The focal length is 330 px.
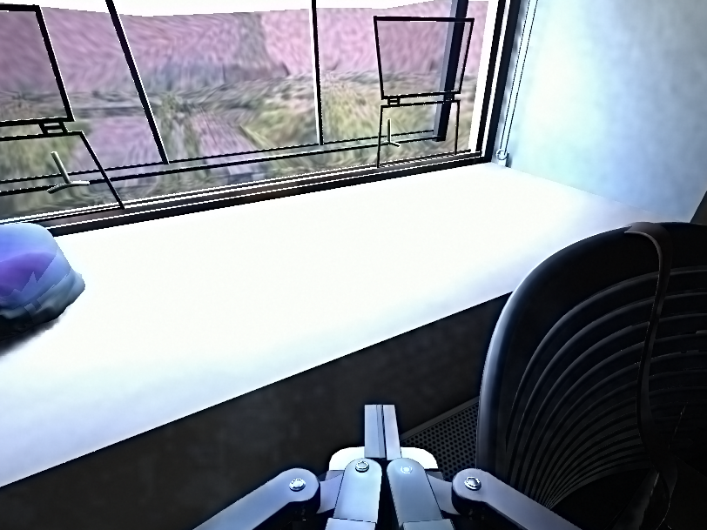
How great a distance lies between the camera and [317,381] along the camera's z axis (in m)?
0.34

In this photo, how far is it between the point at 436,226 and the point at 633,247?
301 millimetres

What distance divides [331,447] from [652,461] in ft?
1.09

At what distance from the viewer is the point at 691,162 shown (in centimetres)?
54.5

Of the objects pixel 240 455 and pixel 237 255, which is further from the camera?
pixel 237 255

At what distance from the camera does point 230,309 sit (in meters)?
0.41

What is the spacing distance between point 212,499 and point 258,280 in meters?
0.25

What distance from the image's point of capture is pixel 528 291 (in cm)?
24.7

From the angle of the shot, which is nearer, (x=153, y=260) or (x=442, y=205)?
(x=153, y=260)

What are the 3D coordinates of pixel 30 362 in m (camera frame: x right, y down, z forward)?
(-0.329, 0.102, 0.351)

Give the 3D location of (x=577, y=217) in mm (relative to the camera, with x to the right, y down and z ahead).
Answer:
(419, -86, 604)

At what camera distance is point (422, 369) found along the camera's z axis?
1.356 ft

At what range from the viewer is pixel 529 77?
77.9 cm

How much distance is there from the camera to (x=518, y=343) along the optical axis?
223 millimetres

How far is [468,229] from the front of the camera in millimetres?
576

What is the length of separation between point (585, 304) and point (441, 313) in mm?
144

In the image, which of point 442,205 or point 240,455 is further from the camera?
point 442,205
